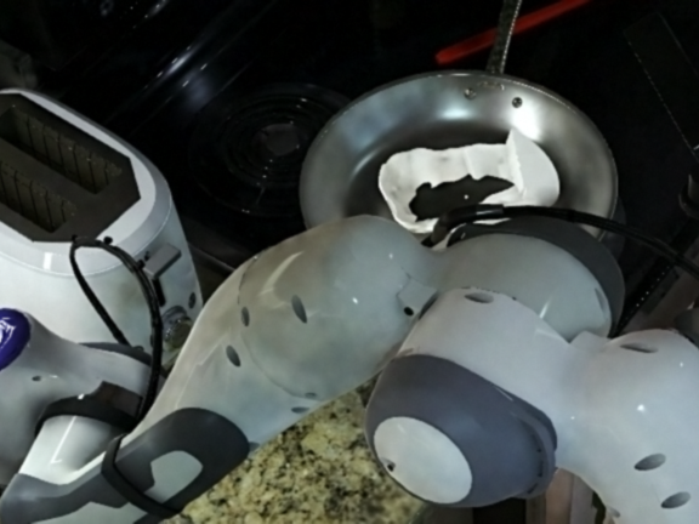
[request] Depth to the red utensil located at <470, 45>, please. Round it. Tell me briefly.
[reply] The camera is 2.3 meters from the red utensil located at <470, 45>.
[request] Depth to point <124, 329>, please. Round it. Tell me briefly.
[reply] The camera is 2.0 meters from point <124, 329>.
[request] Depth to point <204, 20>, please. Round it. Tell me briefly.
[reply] The camera is 2.3 meters from point <204, 20>.
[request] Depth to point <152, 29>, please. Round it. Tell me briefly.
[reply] The camera is 2.3 meters from point <152, 29>.
